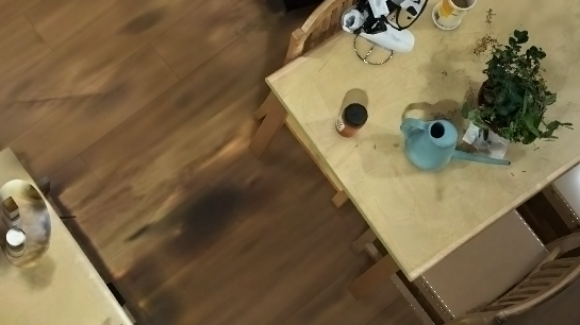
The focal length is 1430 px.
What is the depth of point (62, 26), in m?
5.16
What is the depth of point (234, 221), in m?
5.00
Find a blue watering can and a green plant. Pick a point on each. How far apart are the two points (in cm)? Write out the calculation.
Blue watering can: at (436, 136), depth ≈ 438.6 cm
Green plant: at (509, 98), depth ≈ 432.1 cm
Offset across the image ≈ 23.9 cm
Depth offset = 438.6 − 432.1 = 6.5 cm
Distance = √(offset across the image² + depth offset²) = √(23.9² + 6.5²) = 24.8 cm
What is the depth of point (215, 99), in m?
5.13
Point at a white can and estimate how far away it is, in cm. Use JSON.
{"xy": [449, 18], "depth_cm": 443.1}
